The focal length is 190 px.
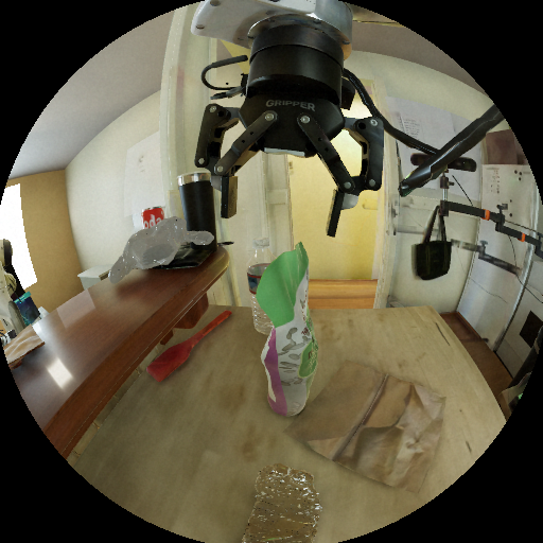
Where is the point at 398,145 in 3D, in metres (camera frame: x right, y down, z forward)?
(1.004, -0.996, 1.061)

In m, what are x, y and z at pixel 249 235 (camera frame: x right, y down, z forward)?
(-0.186, -0.304, 1.621)

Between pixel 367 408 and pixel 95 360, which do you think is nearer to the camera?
pixel 95 360

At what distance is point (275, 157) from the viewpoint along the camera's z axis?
132.7 centimetres

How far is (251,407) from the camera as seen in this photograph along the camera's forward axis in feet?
0.75

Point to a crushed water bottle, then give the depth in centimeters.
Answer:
[277, 485], 9.6 centimeters

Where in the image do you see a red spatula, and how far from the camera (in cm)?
(156, 369), 28.1 cm

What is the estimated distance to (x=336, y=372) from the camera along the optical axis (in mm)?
272

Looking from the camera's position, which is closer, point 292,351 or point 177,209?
point 292,351

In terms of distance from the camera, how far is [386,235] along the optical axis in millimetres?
1421

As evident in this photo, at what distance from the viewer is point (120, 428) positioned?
0.16 meters

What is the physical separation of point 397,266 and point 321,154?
1.73 meters

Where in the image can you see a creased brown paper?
(378, 428)

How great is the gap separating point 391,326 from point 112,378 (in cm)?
47.7

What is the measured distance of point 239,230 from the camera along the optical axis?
1619 mm

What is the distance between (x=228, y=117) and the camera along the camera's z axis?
117 mm

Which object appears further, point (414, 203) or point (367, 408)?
point (414, 203)

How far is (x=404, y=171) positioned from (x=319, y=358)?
1595mm

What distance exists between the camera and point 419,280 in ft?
4.79

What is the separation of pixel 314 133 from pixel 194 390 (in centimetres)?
35.9
